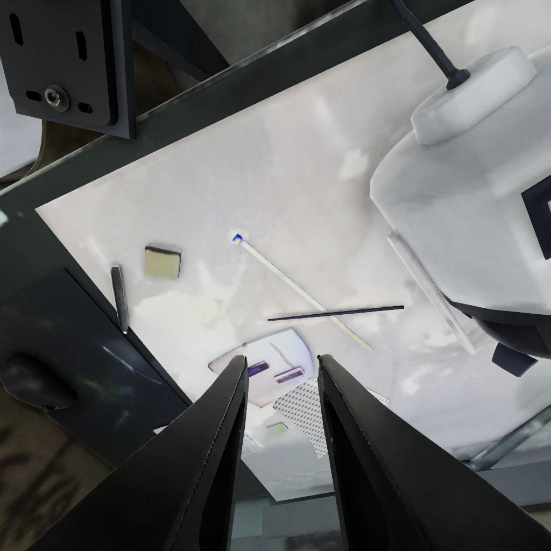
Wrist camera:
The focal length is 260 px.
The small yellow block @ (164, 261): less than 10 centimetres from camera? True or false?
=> false
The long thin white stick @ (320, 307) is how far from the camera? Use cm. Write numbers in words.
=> twenty-eight centimetres
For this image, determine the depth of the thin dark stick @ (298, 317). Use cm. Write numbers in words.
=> twenty-eight centimetres
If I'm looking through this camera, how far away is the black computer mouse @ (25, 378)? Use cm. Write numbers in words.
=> thirty-two centimetres
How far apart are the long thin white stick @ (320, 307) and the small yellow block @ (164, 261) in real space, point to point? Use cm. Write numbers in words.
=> seventeen centimetres
